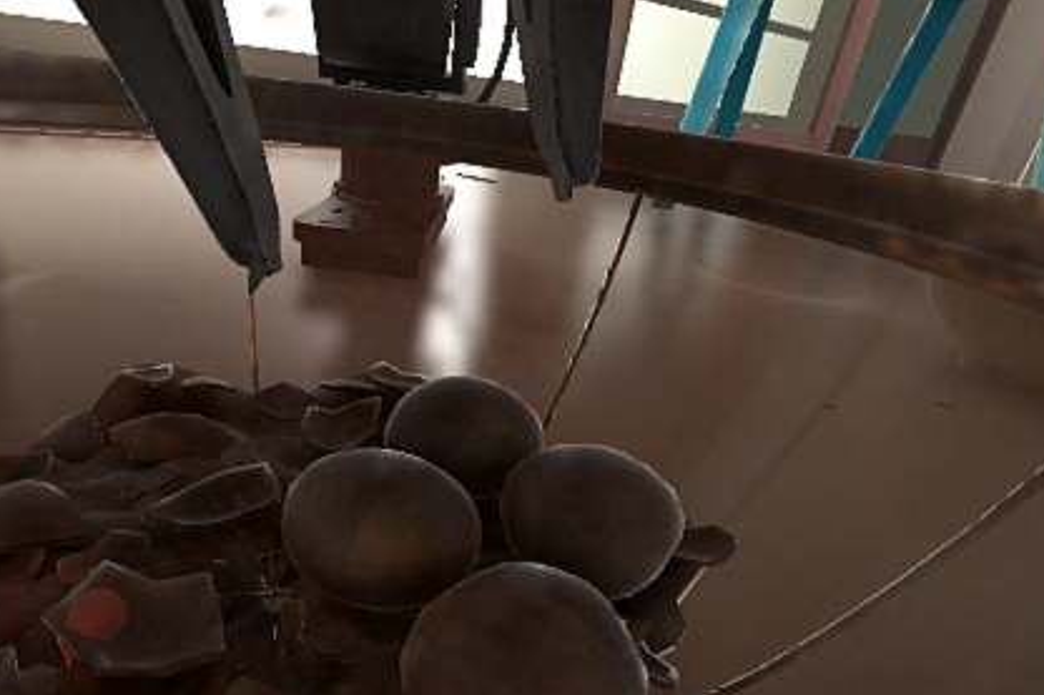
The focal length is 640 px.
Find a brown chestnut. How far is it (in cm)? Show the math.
Pixel: (558, 490)
Opposite edges: (507, 477), (672, 552)
Size in pixels = √((672 − 507)² + (552 − 477)²) = 181 px
Actual size ≈ 2.7 cm
Distance from the camera = focal length × actual size / size in pixels = 640 × 2.7 / 181 = 9.5 cm
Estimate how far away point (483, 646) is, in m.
0.07
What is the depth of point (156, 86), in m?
0.07
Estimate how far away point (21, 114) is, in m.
0.12
